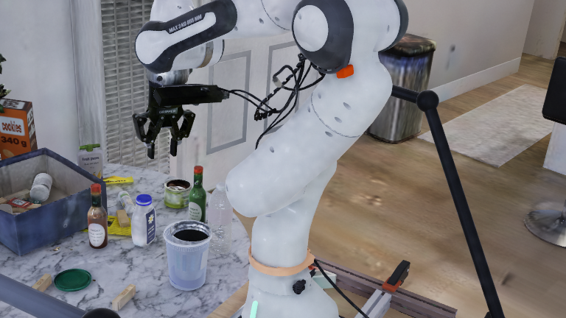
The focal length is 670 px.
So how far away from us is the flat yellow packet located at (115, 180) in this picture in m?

2.08 metres

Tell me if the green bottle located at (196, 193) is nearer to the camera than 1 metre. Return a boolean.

false

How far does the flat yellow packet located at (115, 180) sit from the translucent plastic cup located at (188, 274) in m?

0.62 metres

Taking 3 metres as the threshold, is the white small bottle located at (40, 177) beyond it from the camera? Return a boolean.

false

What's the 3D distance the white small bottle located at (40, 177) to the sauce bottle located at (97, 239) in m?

0.37 metres

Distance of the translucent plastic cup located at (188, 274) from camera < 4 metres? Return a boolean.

true

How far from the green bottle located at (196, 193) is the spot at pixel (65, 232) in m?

0.36 metres

